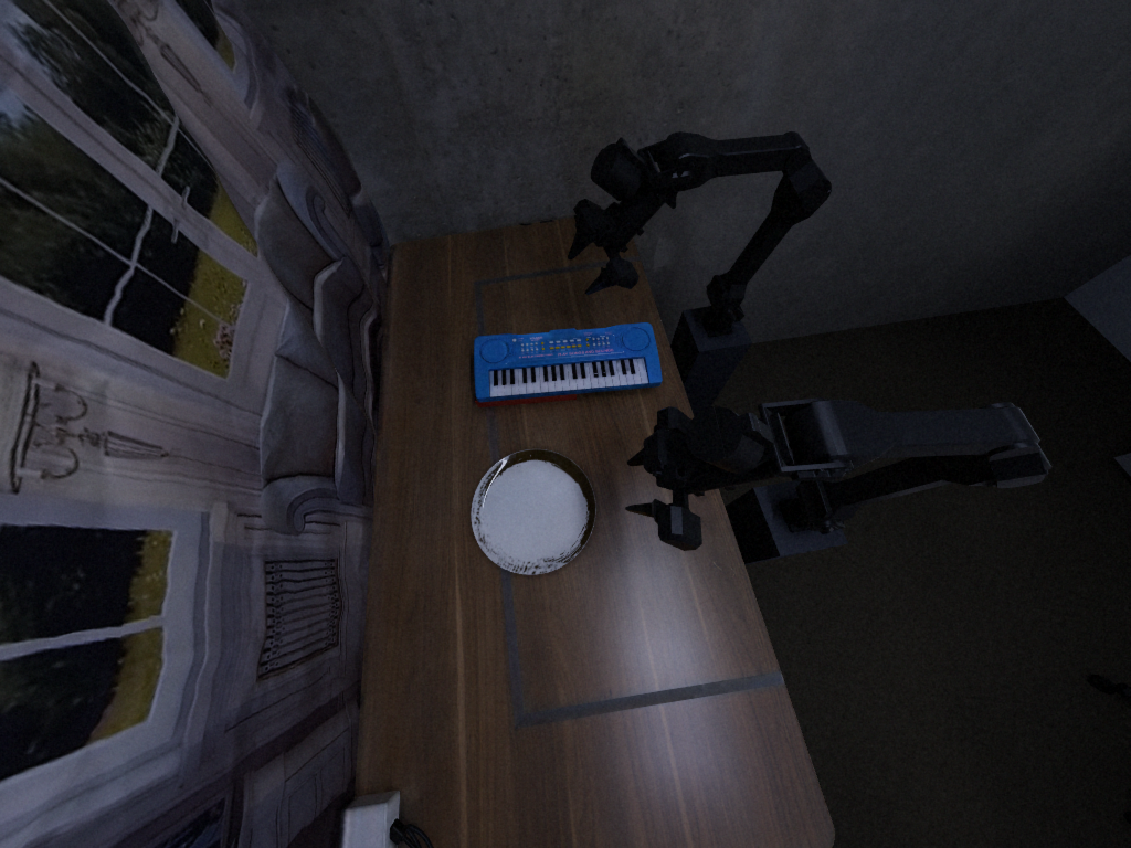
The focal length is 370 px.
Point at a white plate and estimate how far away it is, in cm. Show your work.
Position in the image: (529, 530)
Edges: (488, 557), (578, 467)
Apparent span = √((578 − 488)² + (557 − 467)²) = 127 px
True span ≈ 26.2 cm
Distance = focal length × true span ÷ apparent span = 370 × 26.2 ÷ 127 = 76.3 cm
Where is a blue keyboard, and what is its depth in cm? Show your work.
Position in the image: (534, 374)
Edges: (474, 369), (658, 354)
Apparent span = √((658 − 474)² + (369 − 354)²) = 185 px
True span ≈ 42.6 cm
Distance = focal length × true span ÷ apparent span = 370 × 42.6 ÷ 185 = 85.2 cm
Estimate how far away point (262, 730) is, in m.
0.451
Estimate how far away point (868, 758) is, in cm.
125.2
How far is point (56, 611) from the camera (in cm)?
28.7
